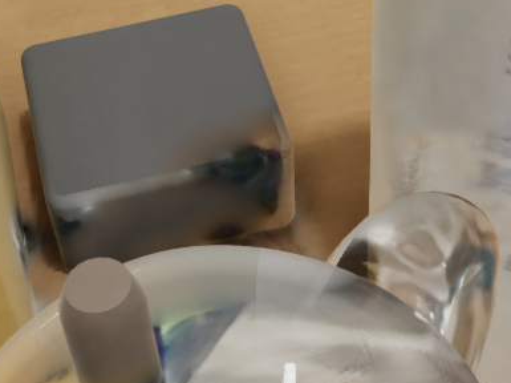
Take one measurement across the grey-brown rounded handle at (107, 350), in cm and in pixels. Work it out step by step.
Physical size ≈ 1.0 cm
Edges: (71, 359), (155, 340)
Size in the image = √((155 − 71)² + (359 − 340)²) = 86 px
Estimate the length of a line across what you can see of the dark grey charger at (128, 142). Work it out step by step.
Physical size ≈ 6.7 cm
Edges: (38, 162), (280, 111)
Size in the image = √((280 − 38)² + (162 − 111)²) = 247 px
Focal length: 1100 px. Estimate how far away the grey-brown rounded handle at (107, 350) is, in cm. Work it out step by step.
Depth = focal length × physical size ÷ size in the image = 1100 × 1.0 ÷ 86 = 12.8 cm
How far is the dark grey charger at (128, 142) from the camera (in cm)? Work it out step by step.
Depth = focal length × physical size ÷ size in the image = 1100 × 6.7 ÷ 247 = 29.8 cm
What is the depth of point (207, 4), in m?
0.381
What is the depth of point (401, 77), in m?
0.208
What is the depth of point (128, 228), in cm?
29.8
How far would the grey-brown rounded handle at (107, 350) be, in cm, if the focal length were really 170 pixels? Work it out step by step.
Depth = focal length × physical size ÷ size in the image = 170 × 1.0 ÷ 86 = 2.0 cm
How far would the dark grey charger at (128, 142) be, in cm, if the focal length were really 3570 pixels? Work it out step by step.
Depth = focal length × physical size ÷ size in the image = 3570 × 6.7 ÷ 247 = 96.8 cm
